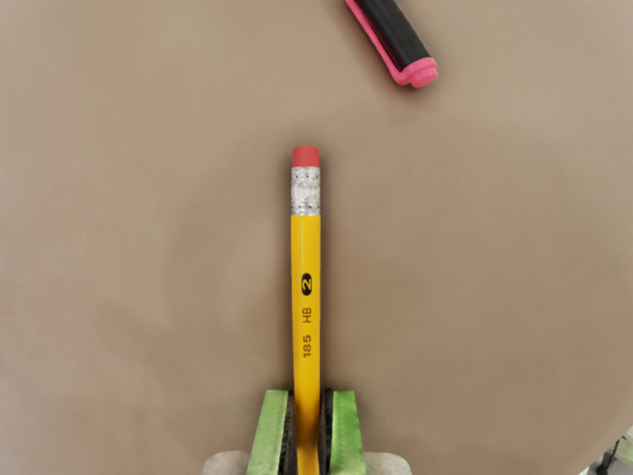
From where this photo was taken, how far away is the yellow pencil @ <306, 247>? Report lengths in m.
Answer: 0.074
Give me the depth of the surface at <436, 257>. Report lengths in m.
Answer: 0.082
The yellow pencil @ <306, 247> from the surface at <429, 379>, distance? Report lengths in m.
Answer: 0.060
Tell me how far into the scene the surface at <107, 376> sits, measured from the camera. Report lengths in m.
Answer: 0.087
In this picture, how far from the camera is the surface at <429, 379>? Report lengths in m.
Answer: 0.087
Quick sanity check: the surface at <72, 186> more than 0.2m out from the camera?
Answer: No
